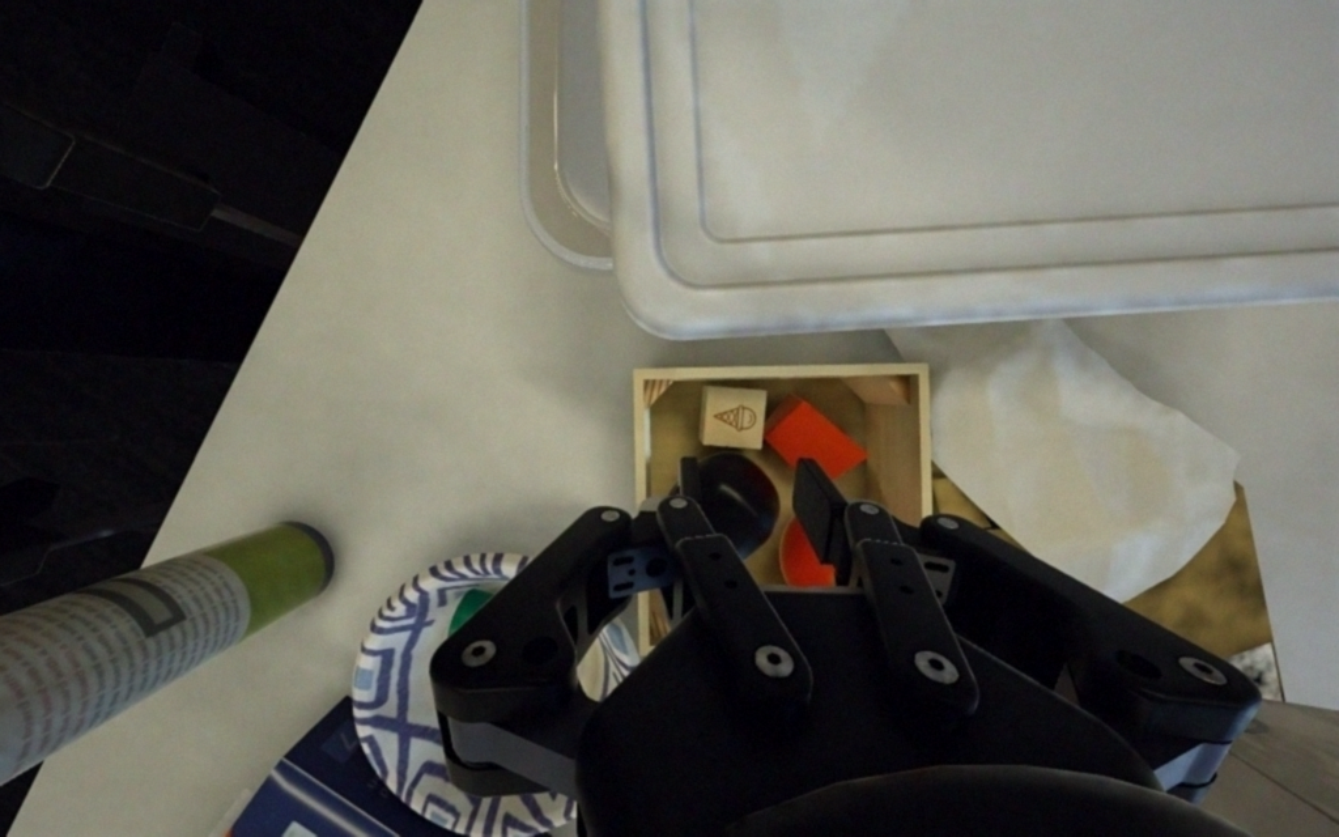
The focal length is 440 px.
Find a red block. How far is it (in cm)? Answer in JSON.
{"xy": [800, 434], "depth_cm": 21.7}
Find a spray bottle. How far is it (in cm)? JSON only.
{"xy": [83, 684], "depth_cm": 14.4}
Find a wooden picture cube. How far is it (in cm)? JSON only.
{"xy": [721, 406], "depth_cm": 21.4}
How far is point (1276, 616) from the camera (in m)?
0.259
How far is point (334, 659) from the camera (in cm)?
25.9
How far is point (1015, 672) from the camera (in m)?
0.076
